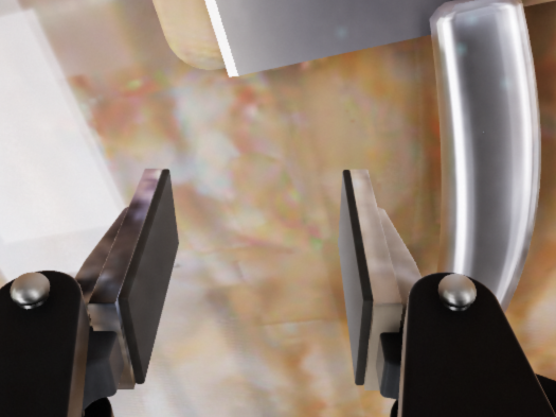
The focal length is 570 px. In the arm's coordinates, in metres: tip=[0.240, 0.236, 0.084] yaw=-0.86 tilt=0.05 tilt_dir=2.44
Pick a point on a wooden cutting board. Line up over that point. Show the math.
Wooden cutting board: at (198, 49)
Spot straight below the gripper: (278, 72)
Offset right in the image ≈ -0.022 m
Offset up in the image ≈ 0.014 m
Image right, in the arm's axes = (cos(yaw), sin(yaw)) = (cos(-0.86), sin(-0.86)) = (0.652, -0.758)
Image up, in the arm's axes = (-sin(yaw), cos(yaw)) = (0.758, 0.652)
Move = offset right × image right + offset up × image up = -0.022 × (0.652, -0.758) + 0.014 × (0.758, 0.652) = (-0.004, 0.026) m
New position = tip + move = (0.240, 0.236) + (-0.004, 0.026) = (0.236, 0.262) m
Length of the move = √((-0.004)² + 0.026²) = 0.026 m
Lined up before the move (within 0.02 m)? 0.026 ≥ 0.02, so no
